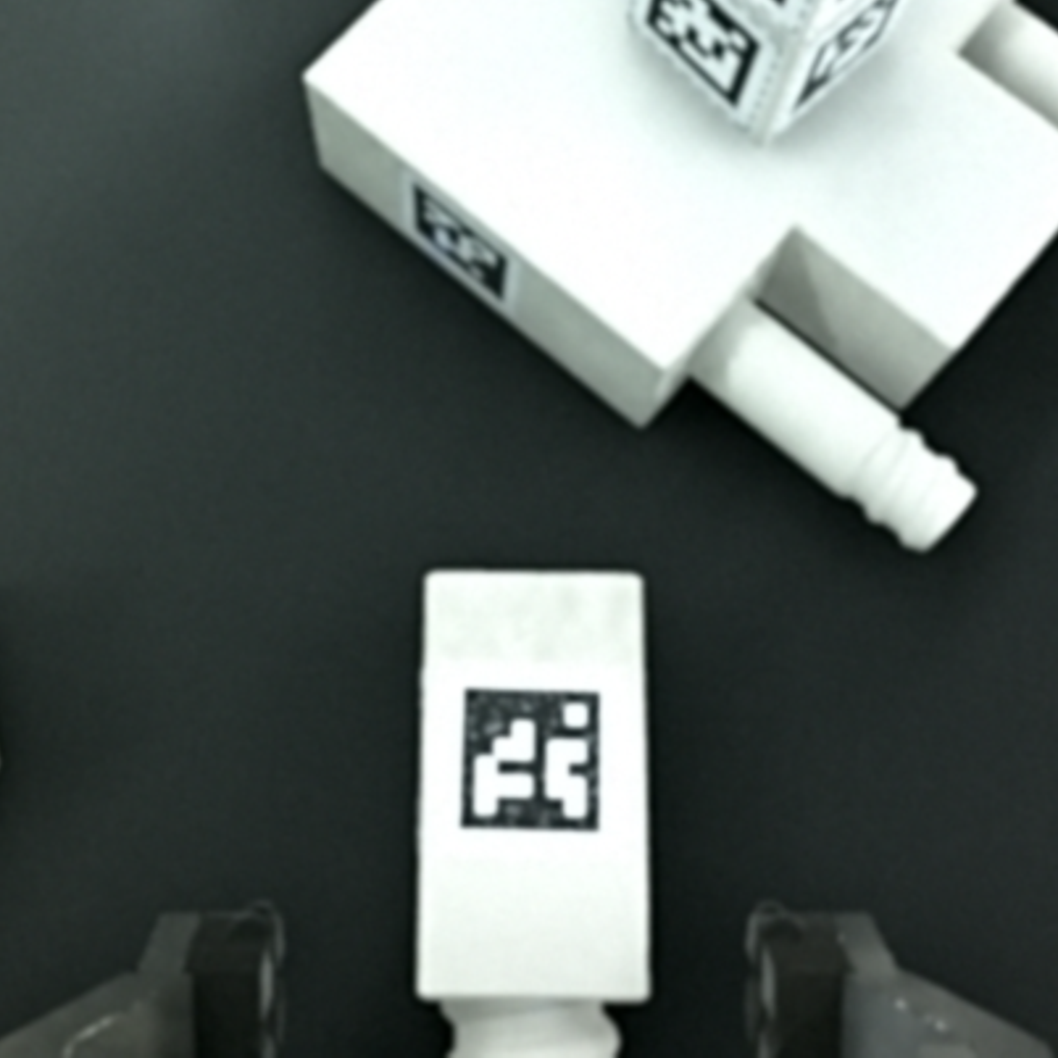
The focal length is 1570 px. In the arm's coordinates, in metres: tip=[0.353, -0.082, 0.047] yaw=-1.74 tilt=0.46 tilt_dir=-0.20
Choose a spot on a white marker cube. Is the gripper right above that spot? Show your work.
White marker cube: at (740, 48)
Where the gripper would land: (514, 962)
Offset right in the picture ≈ 0.032 m
Offset up in the picture ≈ 0.121 m
Picture right, in the arm's axes = (cos(yaw), sin(yaw)) = (cos(-1.74), sin(-1.74)) = (-0.168, -0.986)
Picture up, in the arm's axes = (-sin(yaw), cos(yaw)) = (0.986, -0.168)
Move = offset right * picture right + offset up * picture up = 0.032 * (-0.168, -0.986) + 0.121 * (0.986, -0.168) = (0.114, -0.052) m
Target = tip + move = (0.353, -0.082) + (0.114, -0.052) = (0.467, -0.134) m
Distance to move = sqrt(0.114^2 + (-0.052)^2) = 0.125 m
Lined up (within 0.02 m)? 0.125 >= 0.02, so no
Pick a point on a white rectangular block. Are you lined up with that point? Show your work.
White rectangular block: at (498, 648)
Where the gripper would land: (514, 962)
Offset right in the picture ≈ -0.002 m
Offset up in the picture ≈ 0.040 m
Picture right, in the arm's axes = (cos(yaw), sin(yaw)) = (cos(-1.74), sin(-1.74)) = (-0.168, -0.986)
Picture up, in the arm's axes = (-sin(yaw), cos(yaw)) = (0.986, -0.168)
Move = offset right * picture right + offset up * picture up = -0.002 * (-0.168, -0.986) + 0.040 * (0.986, -0.168) = (0.040, -0.005) m
Target = tip + move = (0.353, -0.082) + (0.040, -0.005) = (0.393, -0.087) m
Distance to move = sqrt(0.040^2 + (-0.005)^2) = 0.040 m
Lined up (within 0.02 m)? 0.040 >= 0.02, so no
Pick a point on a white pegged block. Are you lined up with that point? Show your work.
White pegged block: at (514, 98)
Where the gripper would land: (514, 962)
Offset right in the picture ≈ 0.001 m
Offset up in the picture ≈ 0.124 m
Picture right, in the arm's axes = (cos(yaw), sin(yaw)) = (cos(-1.74), sin(-1.74)) = (-0.168, -0.986)
Picture up, in the arm's axes = (-sin(yaw), cos(yaw)) = (0.986, -0.168)
Move = offset right * picture right + offset up * picture up = 0.001 * (-0.168, -0.986) + 0.124 * (0.986, -0.168) = (0.122, -0.022) m
Target = tip + move = (0.353, -0.082) + (0.122, -0.022) = (0.475, -0.104) m
Distance to move = sqrt(0.122^2 + (-0.022)^2) = 0.124 m
Lined up (within 0.02 m)? 0.124 >= 0.02, so no
